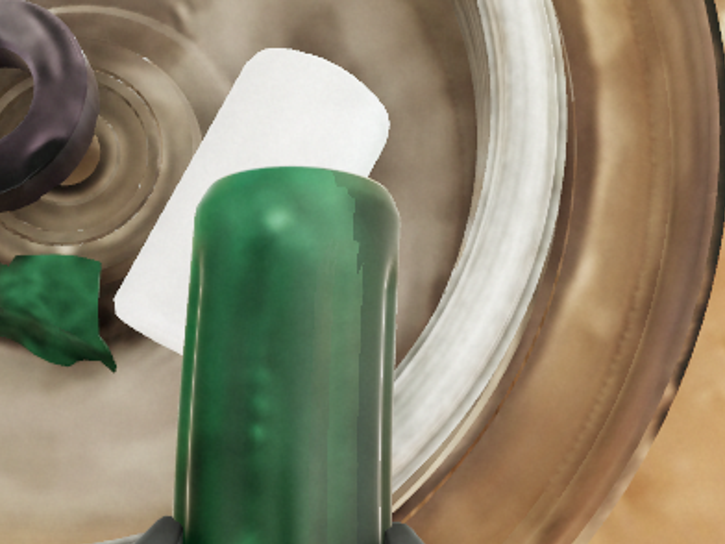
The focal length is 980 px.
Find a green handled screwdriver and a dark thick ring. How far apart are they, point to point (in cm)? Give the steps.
Green handled screwdriver: pixel (270, 282), depth ≈ 10.5 cm
Dark thick ring: pixel (56, 119), depth ≈ 16.5 cm
Gap in the image plane ≈ 5.0 cm
Depth gap = 16.5 - 10.5 = 6.0 cm
Total distance = sqrt(gap in the image plane^2 + depth gap^2) = sqrt(5.0^2 + 6.0^2) = 7.8 cm
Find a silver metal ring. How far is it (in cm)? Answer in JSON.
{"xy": [441, 358], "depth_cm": 14.3}
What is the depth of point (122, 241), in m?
0.170
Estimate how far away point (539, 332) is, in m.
0.155
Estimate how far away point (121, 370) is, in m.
0.173
